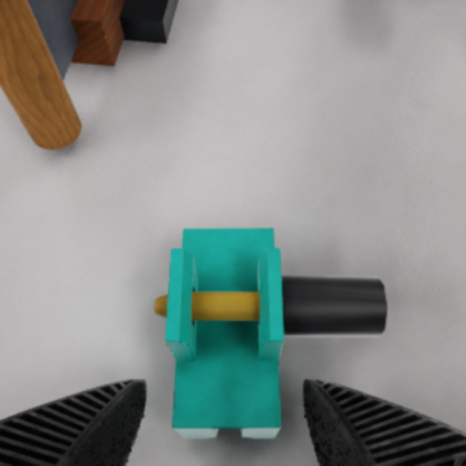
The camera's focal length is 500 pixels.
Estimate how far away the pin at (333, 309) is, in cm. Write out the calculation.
Real span ≈ 1.7 cm
Opposite edges: (333, 276), (333, 337)
Span in the image = 337 - 276 = 61 px
Distance from the camera = focal length · real span / span in the image = 500 · 1.7 / 61 = 13.9 cm
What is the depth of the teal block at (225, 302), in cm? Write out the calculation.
Real span ≈ 6.2 cm
Opposite edges: (225, 227), (225, 428)
Span in the image = 428 - 227 = 201 px
Distance from the camera = focal length · real span / span in the image = 500 · 6.2 / 201 = 15.4 cm
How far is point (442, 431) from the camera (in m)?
0.106
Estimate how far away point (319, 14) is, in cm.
25.9
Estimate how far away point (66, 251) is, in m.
0.198
